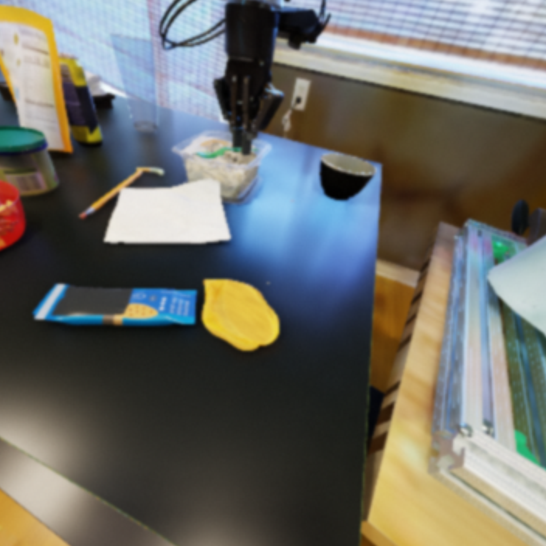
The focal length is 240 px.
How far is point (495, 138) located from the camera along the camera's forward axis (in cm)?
120.6

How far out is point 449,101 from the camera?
118.7cm

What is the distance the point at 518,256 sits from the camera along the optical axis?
30.9 centimetres

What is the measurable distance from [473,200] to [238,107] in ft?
4.588

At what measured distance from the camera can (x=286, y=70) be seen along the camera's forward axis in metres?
1.287

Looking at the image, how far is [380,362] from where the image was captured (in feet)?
3.736

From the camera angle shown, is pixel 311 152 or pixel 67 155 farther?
pixel 311 152

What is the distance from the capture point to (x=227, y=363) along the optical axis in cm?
20.5

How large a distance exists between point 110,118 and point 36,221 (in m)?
0.582

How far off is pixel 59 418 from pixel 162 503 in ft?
0.313

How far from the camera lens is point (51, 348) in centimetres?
18.0

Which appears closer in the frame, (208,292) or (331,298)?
(208,292)

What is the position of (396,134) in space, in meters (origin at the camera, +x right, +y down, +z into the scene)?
(0.577, -0.647, 1.295)

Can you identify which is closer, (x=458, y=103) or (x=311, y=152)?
(x=311, y=152)

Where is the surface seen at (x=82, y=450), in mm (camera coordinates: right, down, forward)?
(-129, 120, 134)

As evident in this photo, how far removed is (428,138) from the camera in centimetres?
127.0

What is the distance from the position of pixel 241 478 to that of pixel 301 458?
0.046 meters

